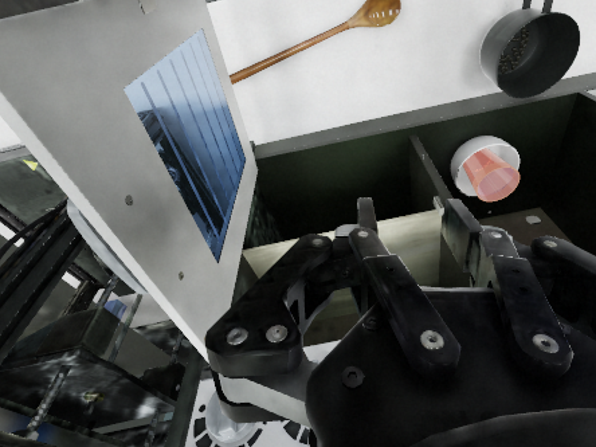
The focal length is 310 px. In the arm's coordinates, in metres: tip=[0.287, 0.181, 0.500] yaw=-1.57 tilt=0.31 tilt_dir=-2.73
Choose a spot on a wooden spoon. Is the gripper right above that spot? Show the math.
Wooden spoon: at (388, 7)
Spot straight below the gripper: (336, 36)
Gap right in the image ~ 0.081 m
Gap up in the image ~ 0.041 m
Image right, in the arm's axes = (cos(yaw), sin(yaw)) = (cos(-1.57), sin(-1.57)) = (0.001, -1.000)
Image up, in the arm's axes = (-sin(yaw), cos(yaw)) = (1.000, 0.001)
Move = gap right * image right + gap up * image up = 0.081 * (0.001, -1.000) + 0.041 * (1.000, 0.001) = (0.041, -0.081) m
Goal = tip + move = (0.287, 0.181) + (0.041, -0.081) = (0.328, 0.100) m
Distance to move = sqrt(0.041**2 + (-0.081)**2) = 0.091 m
Lined up (within 0.02 m)? 0.091 >= 0.02, so no
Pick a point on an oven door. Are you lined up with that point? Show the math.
Oven door: at (117, 138)
Spot straight below the gripper: (336, 36)
Gap right in the image ~ -0.171 m
Gap up in the image ~ 0.022 m (as if seen from straight overhead; perspective puts the point's pixel below the landing spot)
Image right, in the arm's axes = (cos(yaw), sin(yaw)) = (cos(-1.57), sin(-1.57)) = (0.001, -1.000)
Image up, in the arm's axes = (-sin(yaw), cos(yaw)) = (1.000, 0.001)
Move = gap right * image right + gap up * image up = -0.171 * (0.001, -1.000) + 0.022 * (1.000, 0.001) = (0.022, 0.171) m
Goal = tip + move = (0.287, 0.181) + (0.022, 0.171) = (0.309, 0.352) m
Distance to move = sqrt(0.022**2 + 0.171**2) = 0.172 m
Lined up (within 0.02 m)? 0.172 >= 0.02, so no
